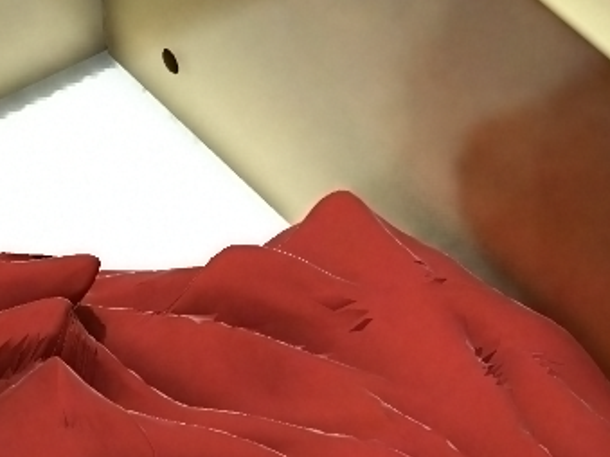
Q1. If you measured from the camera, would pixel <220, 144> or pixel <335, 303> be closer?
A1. pixel <335, 303>

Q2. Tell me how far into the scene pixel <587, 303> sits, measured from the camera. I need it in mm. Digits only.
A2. 886

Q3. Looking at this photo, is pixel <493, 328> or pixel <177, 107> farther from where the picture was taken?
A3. pixel <177, 107>

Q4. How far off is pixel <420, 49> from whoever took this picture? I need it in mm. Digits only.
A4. 902

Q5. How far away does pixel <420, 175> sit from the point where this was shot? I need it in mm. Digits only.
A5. 928

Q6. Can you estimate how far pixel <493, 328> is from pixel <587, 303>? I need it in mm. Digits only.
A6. 22

